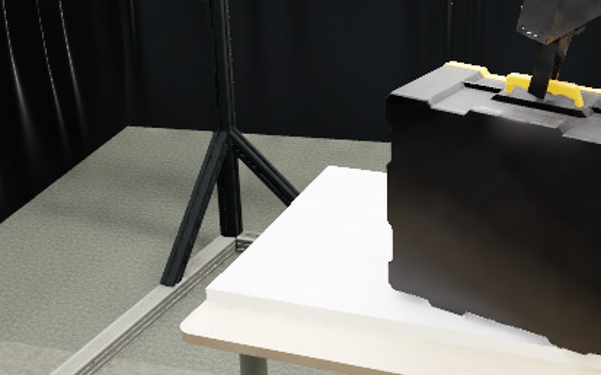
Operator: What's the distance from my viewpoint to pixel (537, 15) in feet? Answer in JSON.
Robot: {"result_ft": 4.8}
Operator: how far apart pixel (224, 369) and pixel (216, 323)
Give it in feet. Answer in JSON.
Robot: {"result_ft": 3.6}
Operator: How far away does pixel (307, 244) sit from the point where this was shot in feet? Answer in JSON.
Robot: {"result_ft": 6.4}
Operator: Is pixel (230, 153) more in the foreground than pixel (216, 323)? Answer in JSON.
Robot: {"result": false}
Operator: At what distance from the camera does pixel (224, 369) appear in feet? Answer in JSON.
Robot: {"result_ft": 9.3}
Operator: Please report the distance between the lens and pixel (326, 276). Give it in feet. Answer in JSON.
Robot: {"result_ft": 6.0}
